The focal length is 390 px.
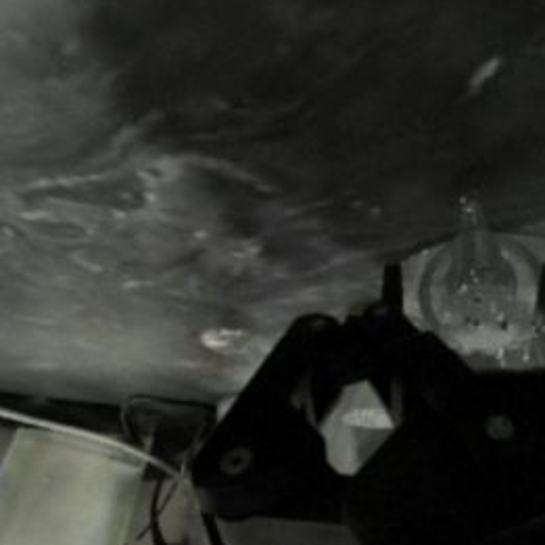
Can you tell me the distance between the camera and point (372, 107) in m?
0.153

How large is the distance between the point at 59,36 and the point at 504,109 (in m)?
0.159

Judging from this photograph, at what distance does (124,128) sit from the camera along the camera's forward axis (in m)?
0.200

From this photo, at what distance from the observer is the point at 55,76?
0.184m

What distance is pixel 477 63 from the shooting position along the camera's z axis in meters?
0.123

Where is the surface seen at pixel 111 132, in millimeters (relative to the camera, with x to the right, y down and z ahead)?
(-54, -60, 204)

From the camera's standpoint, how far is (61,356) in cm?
53.7

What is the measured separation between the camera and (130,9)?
151mm

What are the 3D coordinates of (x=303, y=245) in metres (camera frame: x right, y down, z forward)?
(0.031, -0.018, 0.253)

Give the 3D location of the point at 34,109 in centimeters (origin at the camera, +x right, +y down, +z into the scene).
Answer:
(-7.9, -6.5, 20.3)

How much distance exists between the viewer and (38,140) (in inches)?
8.66

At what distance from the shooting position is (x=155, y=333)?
436 mm

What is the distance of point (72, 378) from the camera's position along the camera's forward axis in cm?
63.4
